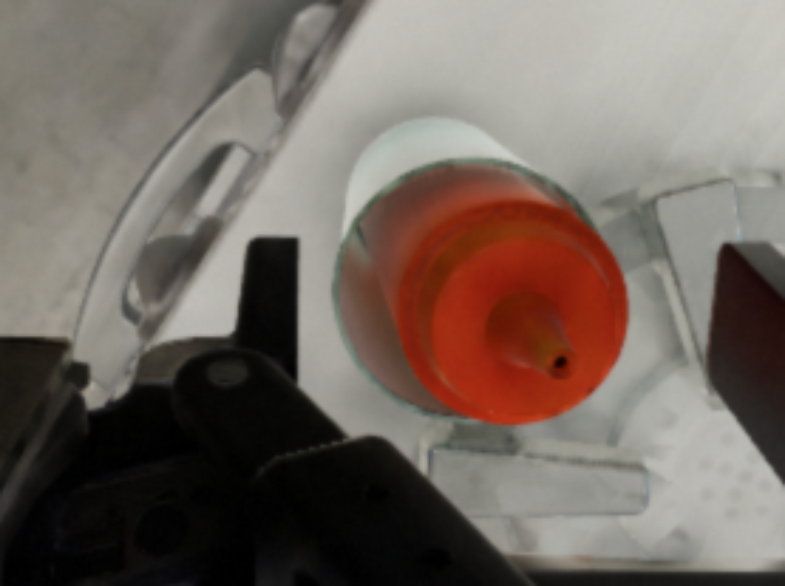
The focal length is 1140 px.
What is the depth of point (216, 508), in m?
0.116
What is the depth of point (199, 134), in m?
0.377
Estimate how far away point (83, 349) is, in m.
0.392
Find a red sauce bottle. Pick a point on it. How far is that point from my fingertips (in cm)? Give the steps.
Where the fingertips would meet: at (495, 287), depth ≈ 16.8 cm
Red sauce bottle: at (460, 290), depth ≈ 16.5 cm
Forward = object depth − fingertip depth = 16.5 − 16.8 = -0.3 cm
Right of the fingertips ≈ -0.6 cm
Down from the fingertips ≈ 0.0 cm
Total distance = √(forward² + right² + down²) = √((-0.3)² + (-0.6)² + 0.0²) = 0.7 cm
